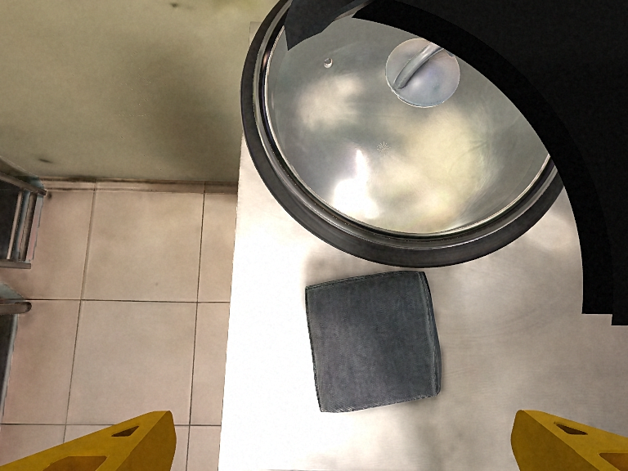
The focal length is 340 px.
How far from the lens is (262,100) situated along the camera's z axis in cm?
30.3

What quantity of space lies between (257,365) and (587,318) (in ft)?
1.279

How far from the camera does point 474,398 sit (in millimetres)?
379

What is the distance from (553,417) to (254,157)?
266 millimetres

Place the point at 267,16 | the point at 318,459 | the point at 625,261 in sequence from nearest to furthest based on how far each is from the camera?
1. the point at 625,261
2. the point at 267,16
3. the point at 318,459

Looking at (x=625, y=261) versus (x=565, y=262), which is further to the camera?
(x=565, y=262)

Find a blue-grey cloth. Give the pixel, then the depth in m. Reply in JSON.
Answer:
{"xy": [397, 338], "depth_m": 0.379}

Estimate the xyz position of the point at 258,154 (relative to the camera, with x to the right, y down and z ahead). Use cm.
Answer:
(-4.9, -7.2, 29.7)

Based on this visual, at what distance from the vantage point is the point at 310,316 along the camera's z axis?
1.254ft

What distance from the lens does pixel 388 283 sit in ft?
1.279

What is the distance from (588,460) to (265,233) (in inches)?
14.19

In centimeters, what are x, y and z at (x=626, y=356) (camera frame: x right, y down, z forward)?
(36.3, 14.0, 38.9)

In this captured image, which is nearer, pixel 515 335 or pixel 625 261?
pixel 625 261

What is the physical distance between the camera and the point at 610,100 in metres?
0.014

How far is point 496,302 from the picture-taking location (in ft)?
1.305

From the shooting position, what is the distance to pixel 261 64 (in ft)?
0.994

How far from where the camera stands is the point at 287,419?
0.372 m

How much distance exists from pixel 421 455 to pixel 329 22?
448 millimetres
